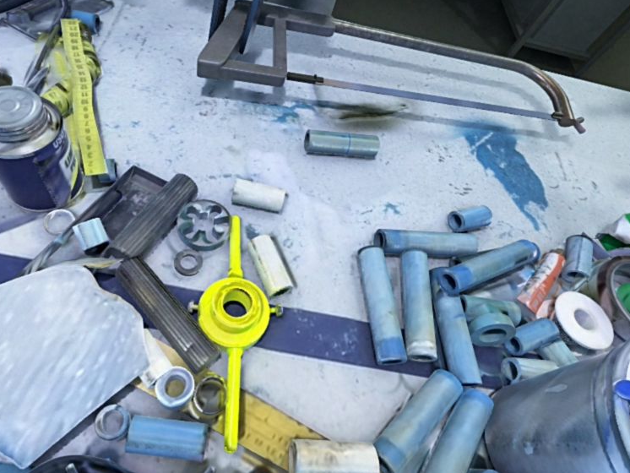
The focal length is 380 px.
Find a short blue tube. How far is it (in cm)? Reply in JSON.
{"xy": [540, 328], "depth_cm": 34.0}
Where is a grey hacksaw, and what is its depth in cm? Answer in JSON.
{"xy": [224, 53], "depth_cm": 39.8}
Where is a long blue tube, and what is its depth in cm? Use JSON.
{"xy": [407, 439], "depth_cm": 27.1}
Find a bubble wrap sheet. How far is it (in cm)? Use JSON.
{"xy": [23, 376], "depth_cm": 24.4}
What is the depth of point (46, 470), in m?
0.224
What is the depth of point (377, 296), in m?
0.328
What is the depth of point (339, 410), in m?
0.297
